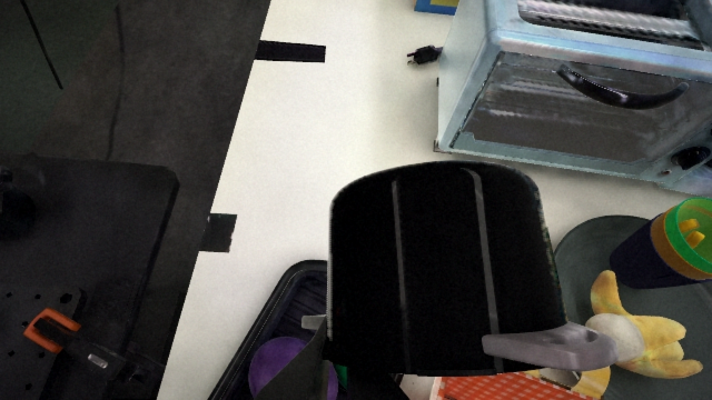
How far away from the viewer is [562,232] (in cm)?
47.6

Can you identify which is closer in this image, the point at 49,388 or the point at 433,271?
the point at 433,271

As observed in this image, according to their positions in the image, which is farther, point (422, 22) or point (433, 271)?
point (422, 22)

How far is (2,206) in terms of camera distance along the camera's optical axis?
0.360 m

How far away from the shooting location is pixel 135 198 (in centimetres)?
42.6

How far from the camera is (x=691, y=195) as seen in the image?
0.525 meters

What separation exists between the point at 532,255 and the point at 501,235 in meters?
0.016

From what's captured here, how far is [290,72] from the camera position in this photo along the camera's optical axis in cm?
57.5

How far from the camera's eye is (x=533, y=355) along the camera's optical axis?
0.120 m

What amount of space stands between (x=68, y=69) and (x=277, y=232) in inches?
66.92

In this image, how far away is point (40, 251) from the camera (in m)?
0.383

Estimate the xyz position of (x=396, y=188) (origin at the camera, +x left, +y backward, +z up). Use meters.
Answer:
(-0.017, -0.149, 0.005)

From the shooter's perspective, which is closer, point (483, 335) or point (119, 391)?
point (483, 335)

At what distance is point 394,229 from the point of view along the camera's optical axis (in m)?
0.145

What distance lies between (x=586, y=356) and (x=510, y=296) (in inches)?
1.12

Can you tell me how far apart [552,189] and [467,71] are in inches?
8.92

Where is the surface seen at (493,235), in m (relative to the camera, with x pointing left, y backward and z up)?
(-0.053, -0.140, -0.013)

